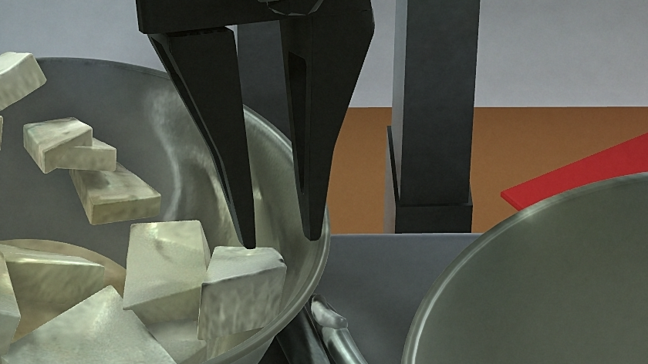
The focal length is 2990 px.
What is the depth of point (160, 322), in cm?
98.1
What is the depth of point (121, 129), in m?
1.039
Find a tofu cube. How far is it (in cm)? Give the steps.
Position in the image: (229, 291)
Endpoints: (200, 290), (280, 297)
Apparent size = sqrt((280 - 200)^2 + (297 - 290)^2) = 80 px
Actual size ≈ 2.6 cm
Distance from the camera = focal length * actual size / apparent size = 2990 * 2.6 / 80 = 97.2 cm
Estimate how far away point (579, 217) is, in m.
0.990
